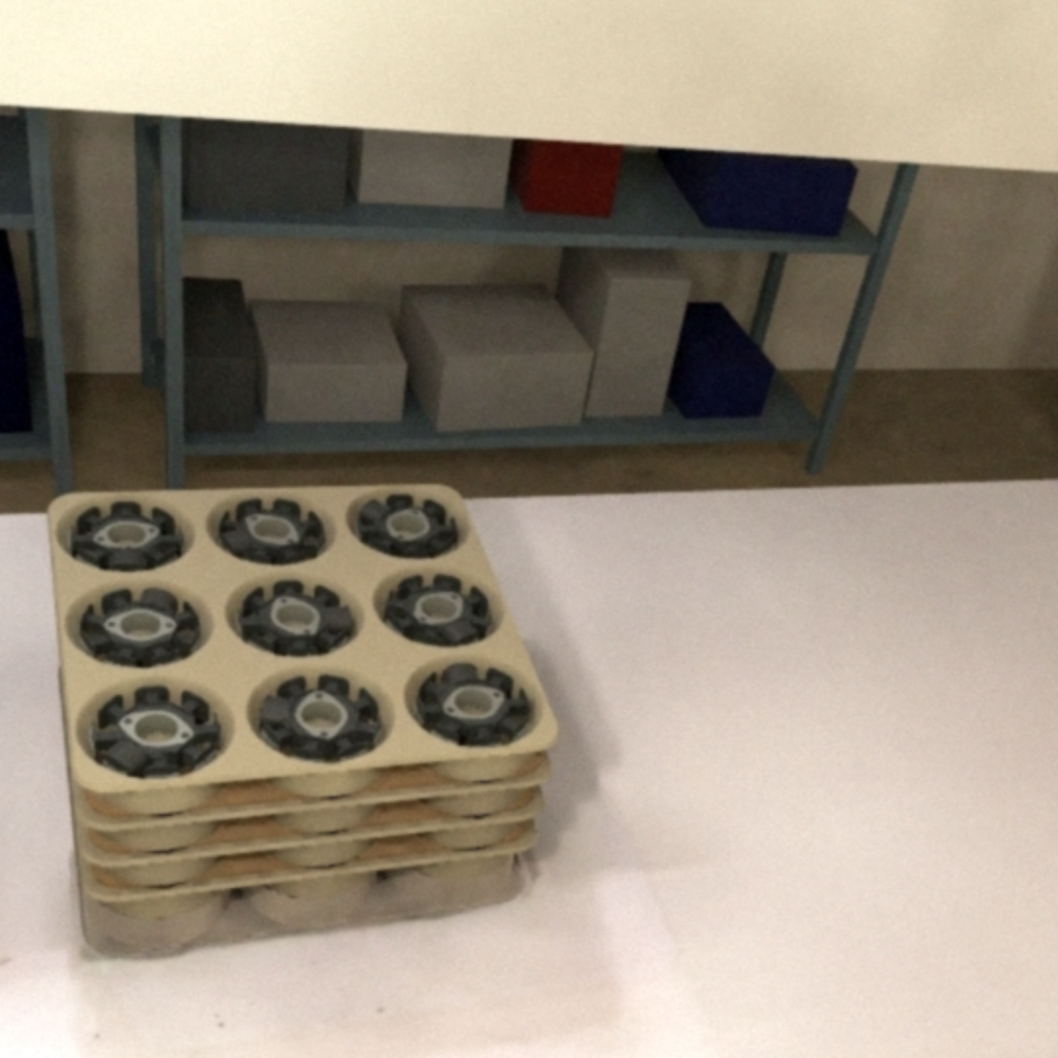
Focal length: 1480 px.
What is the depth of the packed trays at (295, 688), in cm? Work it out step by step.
True span ≈ 34.0 cm
Opposite edges: (64, 710), (532, 666)
Span in pixels = sqrt((532 - 64)^2 + (710 - 666)^2) = 470 px
Depth = focal length * true span / span in pixels = 1480 * 34.0 / 470 = 107.1 cm
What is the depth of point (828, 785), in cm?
139.1
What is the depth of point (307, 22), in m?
0.820
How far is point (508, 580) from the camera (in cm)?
152.8
